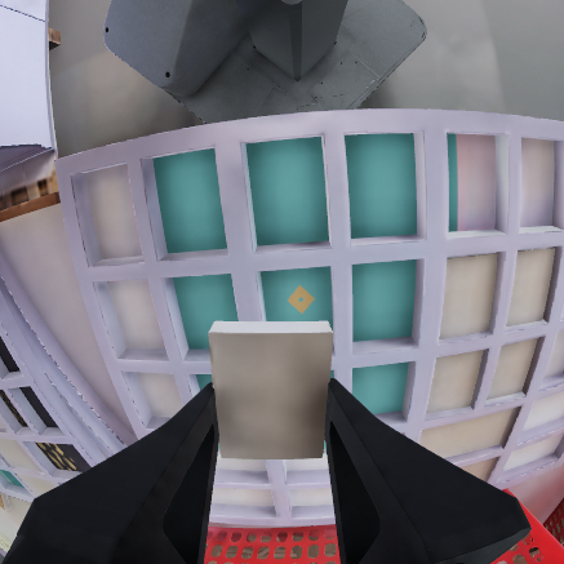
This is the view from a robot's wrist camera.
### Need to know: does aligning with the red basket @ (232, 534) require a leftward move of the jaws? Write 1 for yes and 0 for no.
1

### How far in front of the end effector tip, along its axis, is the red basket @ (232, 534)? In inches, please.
Approx. 3.3 inches.

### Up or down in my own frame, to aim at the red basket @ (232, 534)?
Down.

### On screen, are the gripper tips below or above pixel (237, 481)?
Above.

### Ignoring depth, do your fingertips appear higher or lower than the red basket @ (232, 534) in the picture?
Higher.

